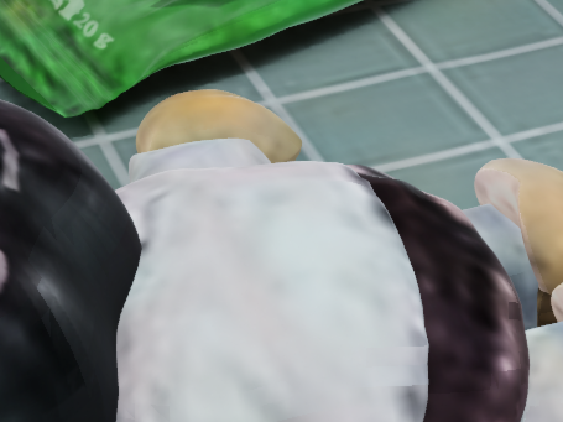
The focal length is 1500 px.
Query: How far into the scene is point (443,140), counting from the camera?
Result: 39.4 centimeters
Query: Straight-line distance, point (29,417) to point (500,244)?
Result: 11.2 centimeters
Query: Need the farther of point (384,40) and point (401,378) from the camera.
Result: point (384,40)
Query: Work out how far point (401,378) is from point (384,40).
Result: 18.9 centimeters
Query: Can you measure point (269,95) to point (443,140)?
Result: 5.1 centimeters
